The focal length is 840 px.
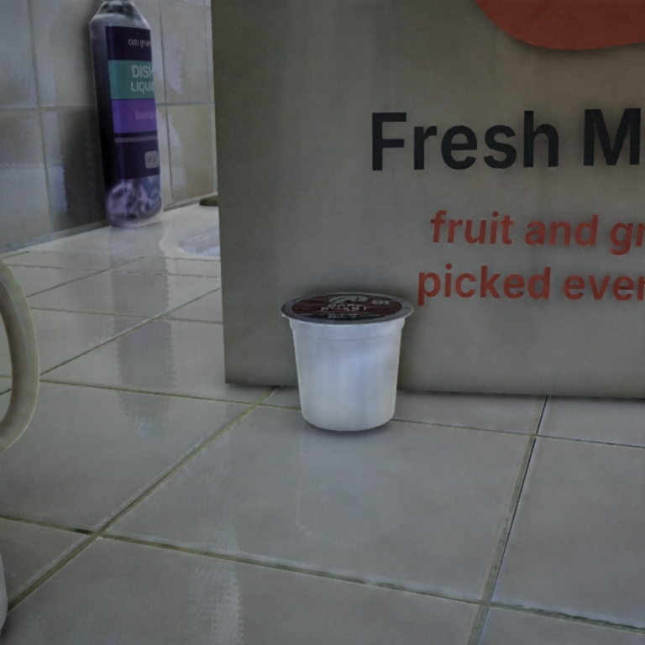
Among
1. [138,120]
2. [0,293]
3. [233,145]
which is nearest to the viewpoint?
[0,293]

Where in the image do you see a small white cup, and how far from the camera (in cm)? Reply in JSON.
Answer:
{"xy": [358, 329], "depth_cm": 29.8}

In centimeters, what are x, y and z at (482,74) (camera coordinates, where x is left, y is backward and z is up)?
(-6.3, -32.8, 9.7)

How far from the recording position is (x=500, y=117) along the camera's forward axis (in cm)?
33.1

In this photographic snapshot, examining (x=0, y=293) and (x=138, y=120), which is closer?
(x=0, y=293)

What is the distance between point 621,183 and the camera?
32.9 centimetres

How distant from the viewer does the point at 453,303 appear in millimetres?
345

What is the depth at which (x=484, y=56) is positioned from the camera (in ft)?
1.07

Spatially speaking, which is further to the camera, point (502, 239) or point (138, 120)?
point (138, 120)

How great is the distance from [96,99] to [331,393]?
1.940 feet

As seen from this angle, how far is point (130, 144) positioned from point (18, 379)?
59.7 cm

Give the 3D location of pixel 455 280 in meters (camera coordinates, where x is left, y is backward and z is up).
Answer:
(-0.054, -0.343, 0.017)

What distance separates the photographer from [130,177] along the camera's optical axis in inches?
32.02

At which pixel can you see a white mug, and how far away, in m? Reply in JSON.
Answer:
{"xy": [21, 315], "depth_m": 0.245}

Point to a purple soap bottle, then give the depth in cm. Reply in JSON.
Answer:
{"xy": [134, 108], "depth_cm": 80.5}

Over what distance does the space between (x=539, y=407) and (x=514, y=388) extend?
0.01 metres

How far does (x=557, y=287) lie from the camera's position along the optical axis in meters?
0.34

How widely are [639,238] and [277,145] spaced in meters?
0.15

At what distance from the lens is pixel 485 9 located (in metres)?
0.32

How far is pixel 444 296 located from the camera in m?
0.34
